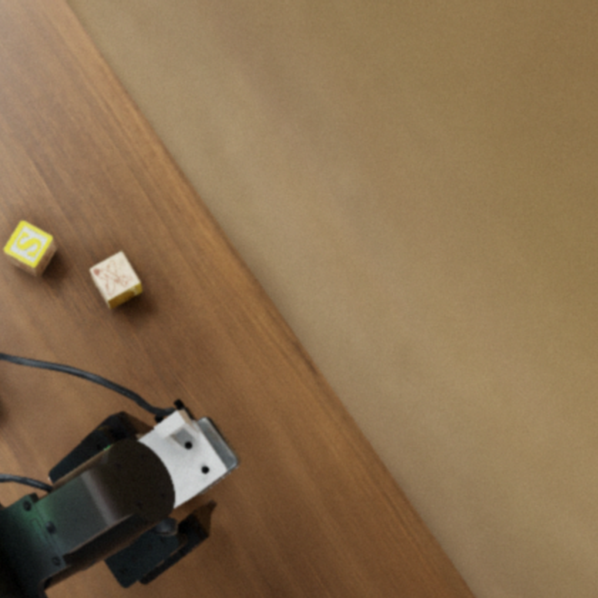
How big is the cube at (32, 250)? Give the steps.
True span ≈ 3.7 cm
Endpoints: (11, 237), (49, 260)
Span in the image = sqrt((49 - 11)^2 + (260 - 237)^2) = 44 px
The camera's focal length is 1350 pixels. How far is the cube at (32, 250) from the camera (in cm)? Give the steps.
Depth = focal length * true span / span in the image = 1350 * 3.7 / 44 = 113.5 cm
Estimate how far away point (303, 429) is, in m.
1.065
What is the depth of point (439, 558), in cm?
104.2
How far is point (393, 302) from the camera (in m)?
0.781
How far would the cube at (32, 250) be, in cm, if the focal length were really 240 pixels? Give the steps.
Depth = focal length * true span / span in the image = 240 * 3.7 / 44 = 20.2 cm
